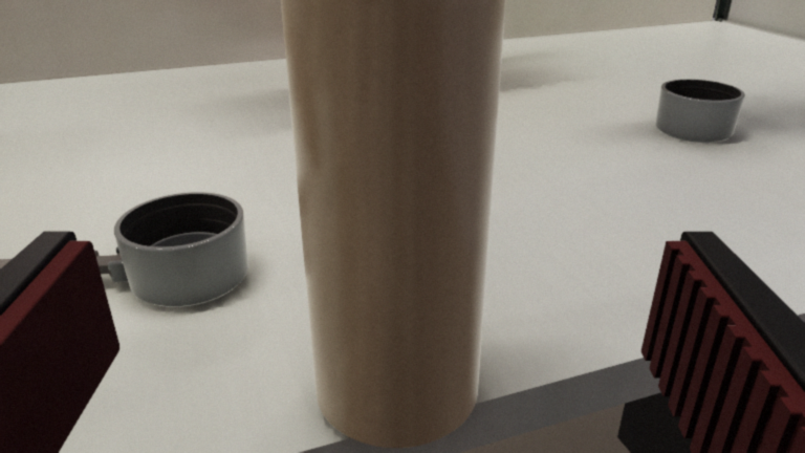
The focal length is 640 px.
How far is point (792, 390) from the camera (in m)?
0.068
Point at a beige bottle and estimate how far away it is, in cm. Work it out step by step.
Position in the image: (388, 244)
Opposite edges: (301, 223), (489, 223)
Size in pixels = 489 - 301 = 188 px
Physical size: about 5.3 cm
Distance = focal length * physical size / size in pixels = 640 * 5.3 / 188 = 18.0 cm
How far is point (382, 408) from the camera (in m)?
0.194
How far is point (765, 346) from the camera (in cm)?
7.4
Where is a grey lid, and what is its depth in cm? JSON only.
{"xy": [188, 246], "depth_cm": 25.7}
